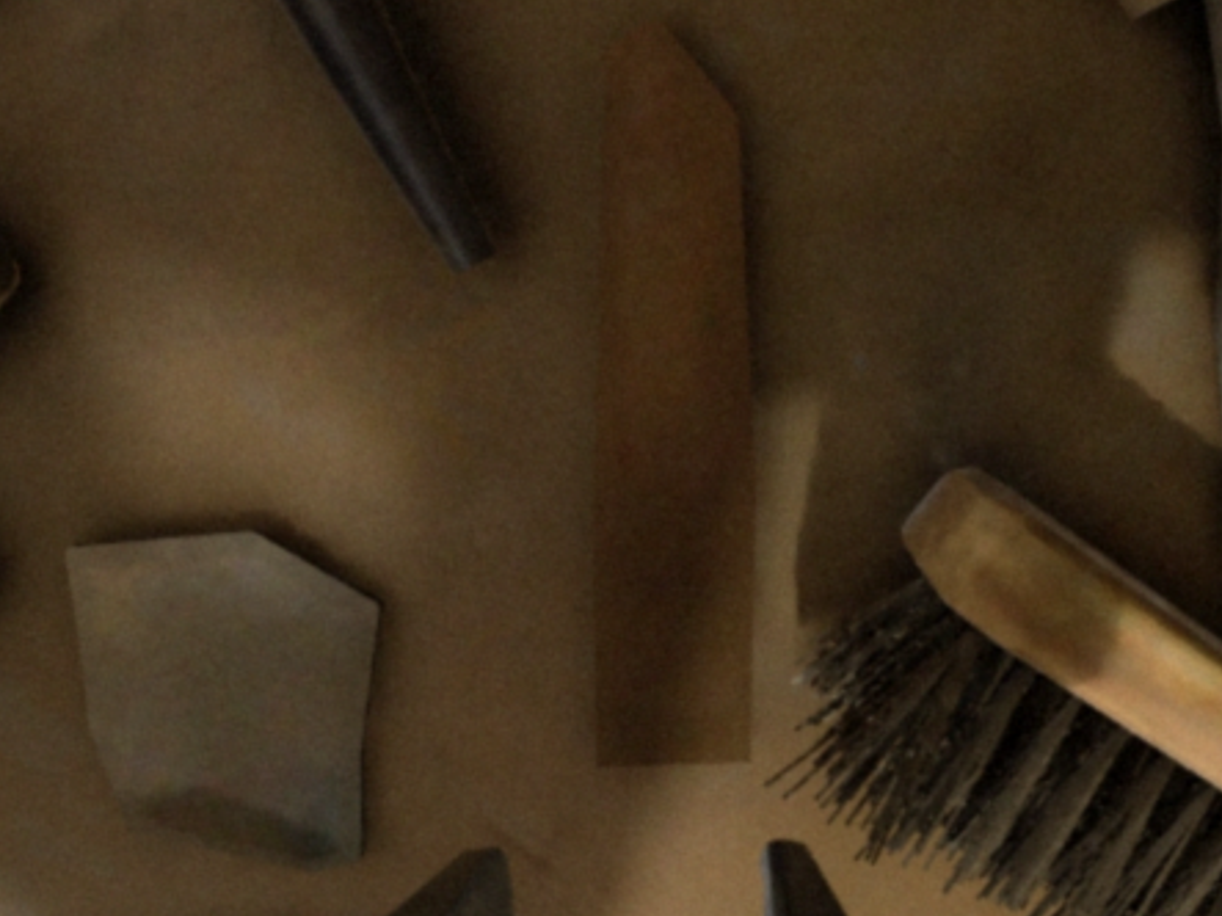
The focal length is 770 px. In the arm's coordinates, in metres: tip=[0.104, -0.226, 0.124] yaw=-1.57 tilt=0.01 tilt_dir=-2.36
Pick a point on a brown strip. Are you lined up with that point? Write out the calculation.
Brown strip: at (690, 693)
Where the gripper would land: (653, 734)
Offset right in the image ≈ 0.006 m
Offset up in the image ≈ 0.008 m
Image right, in the arm's axes = (cos(yaw), sin(yaw)) = (cos(-1.57), sin(-1.57)) = (0.001, -1.000)
Image up, in the arm's axes = (-sin(yaw), cos(yaw)) = (1.000, 0.001)
Move = offset right × image right + offset up × image up = 0.006 × (0.001, -1.000) + 0.008 × (1.000, 0.001) = (0.008, -0.006) m
New position = tip + move = (0.104, -0.226) + (0.008, -0.006) = (0.112, -0.232) m
Length of the move = √(0.008² + (-0.006)²) = 0.010 m
Lined up (within 0.02 m)? 0.010 < 0.02, so yes
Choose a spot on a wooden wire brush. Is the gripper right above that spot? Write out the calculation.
Wooden wire brush: at (1187, 867)
Where the gripper would land: (653, 734)
Offset right in the image ≈ 0.075 m
Offset up in the image ≈ -0.006 m
Image right, in the arm's axes = (cos(yaw), sin(yaw)) = (cos(-1.57), sin(-1.57)) = (0.001, -1.000)
Image up, in the arm's axes = (-sin(yaw), cos(yaw)) = (1.000, 0.001)
Move = offset right × image right + offset up × image up = 0.075 × (0.001, -1.000) + (-0.006) × (1.000, 0.001) = (-0.006, -0.075) m
New position = tip + move = (0.104, -0.226) + (-0.006, -0.075) = (0.098, -0.301) m
Length of the move = √((-0.006)² + (-0.075)²) = 0.075 m
Lined up (within 0.02 m)? 0.075 ≥ 0.02, so no
